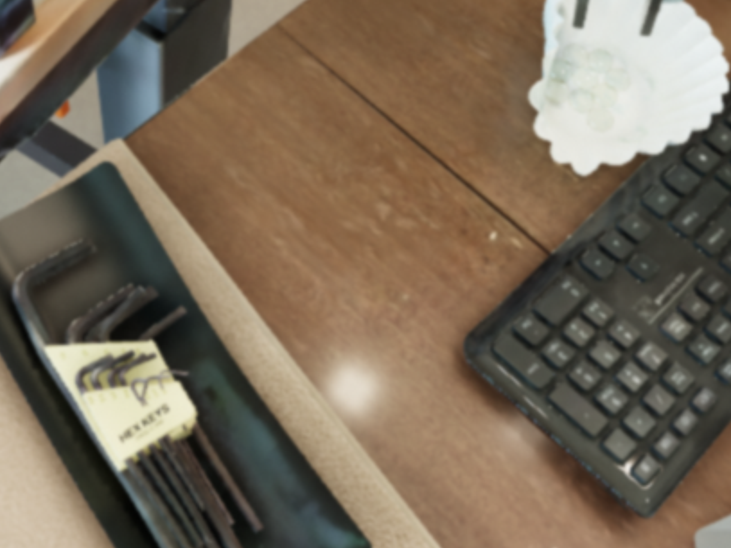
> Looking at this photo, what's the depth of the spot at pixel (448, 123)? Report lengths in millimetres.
About 643 mm.
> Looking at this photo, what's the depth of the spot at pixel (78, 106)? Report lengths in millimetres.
About 1477 mm.
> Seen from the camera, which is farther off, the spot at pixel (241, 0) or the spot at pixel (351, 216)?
The spot at pixel (241, 0).
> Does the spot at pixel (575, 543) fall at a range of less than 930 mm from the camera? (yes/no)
Yes.
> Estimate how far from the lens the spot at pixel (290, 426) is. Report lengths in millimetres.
About 529 mm.
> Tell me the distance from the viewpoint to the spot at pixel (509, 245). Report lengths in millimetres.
About 610 mm.
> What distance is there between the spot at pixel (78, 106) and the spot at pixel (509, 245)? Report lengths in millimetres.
About 1038 mm.
